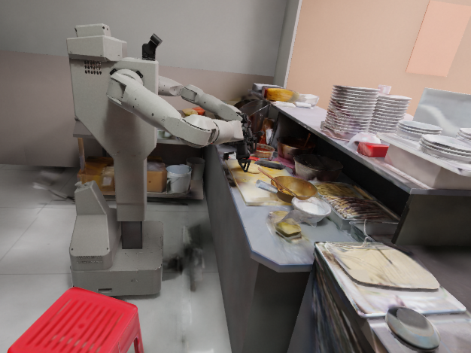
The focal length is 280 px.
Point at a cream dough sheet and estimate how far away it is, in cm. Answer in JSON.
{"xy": [384, 265], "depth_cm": 80.2}
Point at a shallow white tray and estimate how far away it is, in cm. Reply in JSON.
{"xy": [427, 302], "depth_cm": 70.7}
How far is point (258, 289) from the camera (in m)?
1.103
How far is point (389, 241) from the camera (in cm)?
112.4
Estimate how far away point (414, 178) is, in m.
0.893
